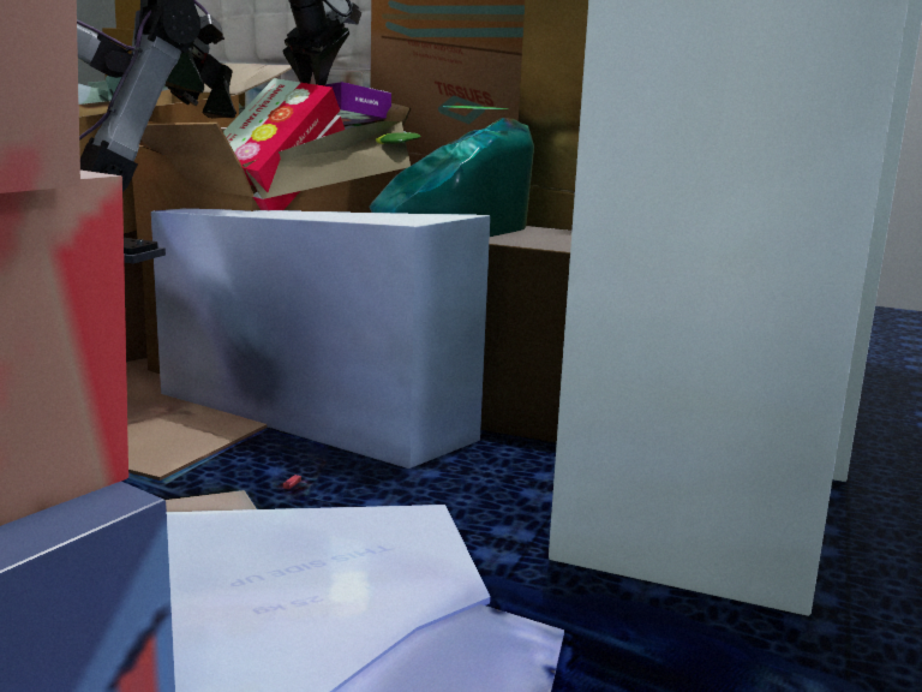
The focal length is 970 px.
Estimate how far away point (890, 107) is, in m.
0.992
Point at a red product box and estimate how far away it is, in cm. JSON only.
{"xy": [289, 102], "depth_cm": 173.2}
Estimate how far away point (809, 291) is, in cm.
106.4
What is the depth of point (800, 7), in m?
0.998
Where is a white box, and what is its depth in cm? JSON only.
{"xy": [316, 324], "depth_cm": 156.2}
